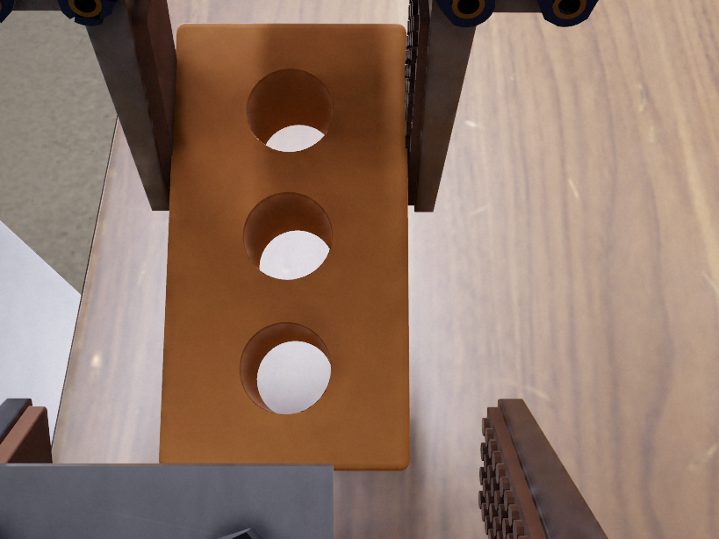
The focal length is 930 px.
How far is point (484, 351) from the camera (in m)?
0.305
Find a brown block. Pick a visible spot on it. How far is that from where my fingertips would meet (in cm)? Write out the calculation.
Where the fingertips would meet: at (271, 422), depth ≈ 18.0 cm
Brown block: at (363, 312), depth ≈ 20.1 cm
Forward = object depth - fingertip depth = 20.1 - 18.0 = 2.1 cm
Right of the fingertips ≈ 1.8 cm
Down from the fingertips ≈ -2.0 cm
Distance = sqrt(forward^2 + right^2 + down^2) = sqrt(2.1^2 + 1.8^2 + (-2.0)^2) = 3.4 cm
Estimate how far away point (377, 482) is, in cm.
28.2
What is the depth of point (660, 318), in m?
0.312
